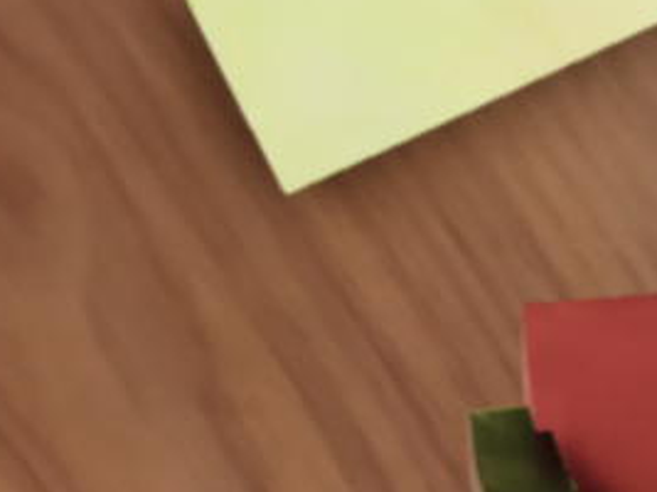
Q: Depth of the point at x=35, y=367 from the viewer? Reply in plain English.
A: The depth is 24.9 cm.
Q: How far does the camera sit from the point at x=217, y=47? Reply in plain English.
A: The depth is 22.0 cm.
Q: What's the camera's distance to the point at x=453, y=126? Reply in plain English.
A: 23.9 cm from the camera.
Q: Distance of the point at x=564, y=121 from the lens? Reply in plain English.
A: It's about 23.8 cm away.
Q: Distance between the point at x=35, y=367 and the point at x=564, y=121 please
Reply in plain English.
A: Looks like 8.1 cm.
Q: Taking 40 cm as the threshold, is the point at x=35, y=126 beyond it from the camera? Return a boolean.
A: false
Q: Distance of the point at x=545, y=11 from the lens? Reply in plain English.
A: 21.9 cm from the camera.
